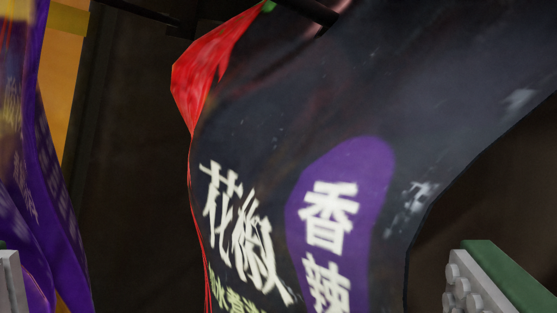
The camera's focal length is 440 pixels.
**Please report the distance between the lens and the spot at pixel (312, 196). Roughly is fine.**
Somewhere near 9 cm.

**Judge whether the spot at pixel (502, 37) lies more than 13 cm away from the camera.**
no

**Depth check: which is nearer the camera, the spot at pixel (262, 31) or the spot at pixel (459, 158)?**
The spot at pixel (459, 158) is closer to the camera.

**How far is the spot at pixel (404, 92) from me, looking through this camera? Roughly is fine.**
Close to 8 cm.

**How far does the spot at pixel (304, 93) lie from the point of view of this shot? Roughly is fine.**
About 12 cm.

